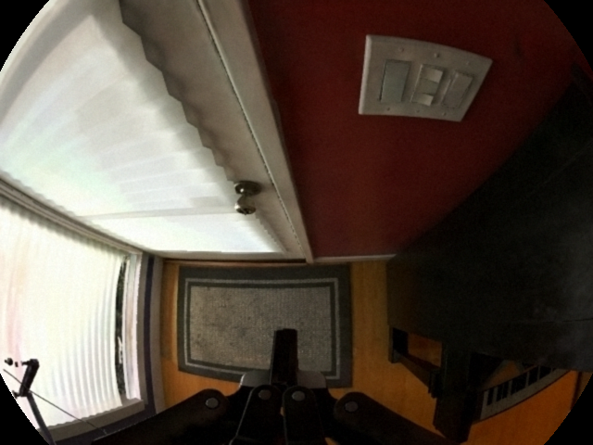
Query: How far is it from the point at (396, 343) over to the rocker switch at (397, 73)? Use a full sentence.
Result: The estimated distance from the rocker switch at (397, 73) to the point at (396, 343) is 1.199 m.
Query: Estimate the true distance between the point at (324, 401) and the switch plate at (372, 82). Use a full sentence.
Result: In the real scene, the point at (324, 401) and the switch plate at (372, 82) are separated by 0.299 m, point to point.
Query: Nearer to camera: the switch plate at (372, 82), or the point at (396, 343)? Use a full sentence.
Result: The nearer to the camera, of the switch plate at (372, 82) and the point at (396, 343), is the switch plate at (372, 82).
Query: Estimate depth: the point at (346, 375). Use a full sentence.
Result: The distance between the lens and the point at (346, 375) is 1.079 m.
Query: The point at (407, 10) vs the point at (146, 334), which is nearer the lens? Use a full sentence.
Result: Comparing the point at (407, 10) and the point at (146, 334), the smaller distance from the camera belongs to the point at (407, 10).
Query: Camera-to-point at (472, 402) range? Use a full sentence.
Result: The image puts the point at (472, 402) at a depth of 0.341 m.
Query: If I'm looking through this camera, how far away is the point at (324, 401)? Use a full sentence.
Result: Looking through the camera, the point at (324, 401) is about 0.066 m away.
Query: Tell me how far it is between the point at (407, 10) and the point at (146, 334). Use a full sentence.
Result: From the point at (407, 10) to the point at (146, 334) it is 1.765 m.
